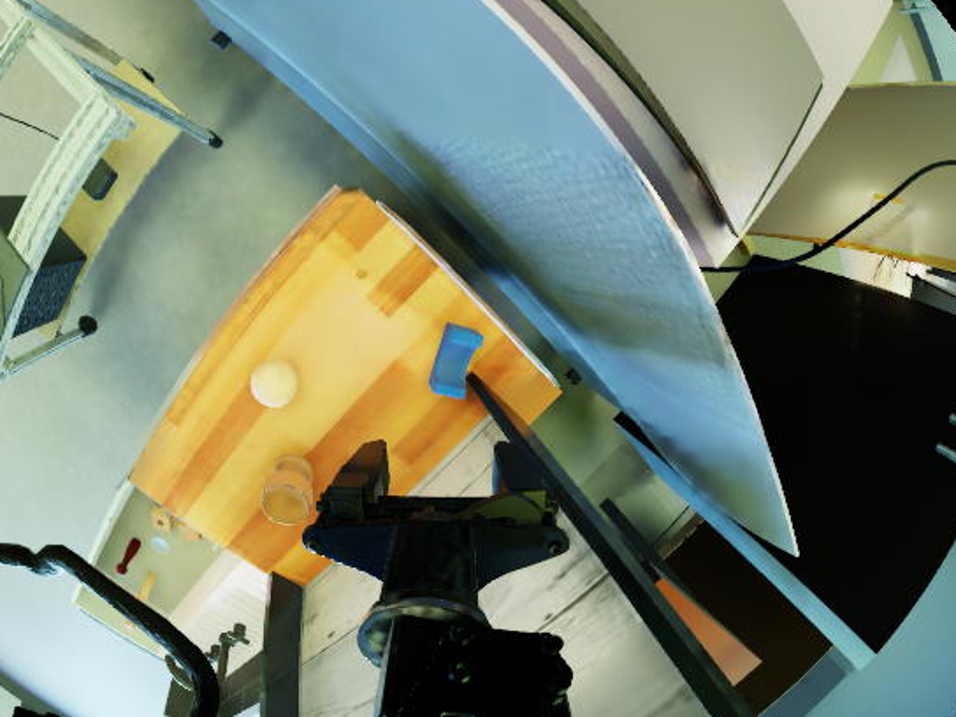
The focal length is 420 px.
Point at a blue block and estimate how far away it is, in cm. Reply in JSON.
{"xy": [450, 345], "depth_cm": 36.8}
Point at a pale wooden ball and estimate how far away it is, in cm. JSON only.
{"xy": [264, 383], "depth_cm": 31.7}
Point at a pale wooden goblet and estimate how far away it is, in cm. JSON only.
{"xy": [289, 477], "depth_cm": 34.4}
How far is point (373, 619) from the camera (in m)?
0.097
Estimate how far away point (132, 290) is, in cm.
73.8
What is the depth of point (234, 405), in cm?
35.6
